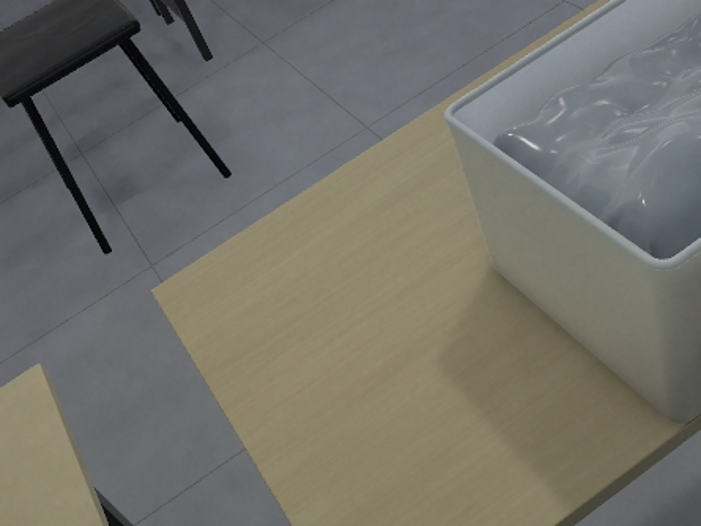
nearer item, the surface at <49, 81> vs the surface at <226, 411>: the surface at <226, 411>
the surface at <481, 88> distance from lens: 605 mm
the surface at <566, 185> camera range: 555 mm
the surface at <640, 57> ↔ the surface at <49, 81> distance: 1488 mm
measured depth of the surface at <640, 57>: 617 mm
farther item, the surface at <624, 115> vs the surface at <224, 290>: the surface at <224, 290>
estimated 3D distance, the surface at <224, 290> to the surface at <226, 411>: 131 mm
